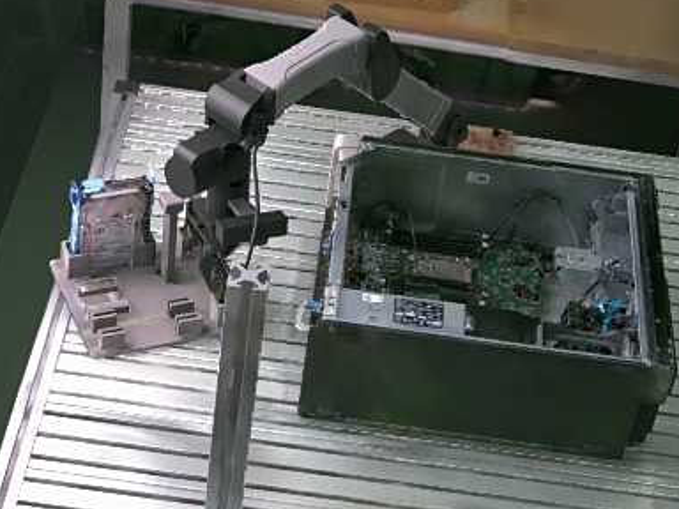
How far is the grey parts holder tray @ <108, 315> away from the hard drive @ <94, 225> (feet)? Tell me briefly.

~0.4ft

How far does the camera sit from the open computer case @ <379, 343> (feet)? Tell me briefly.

Estimated at 7.3ft.

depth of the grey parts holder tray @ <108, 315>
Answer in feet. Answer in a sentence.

It's about 7.9ft away.

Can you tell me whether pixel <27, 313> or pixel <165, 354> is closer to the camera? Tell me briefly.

pixel <165, 354>

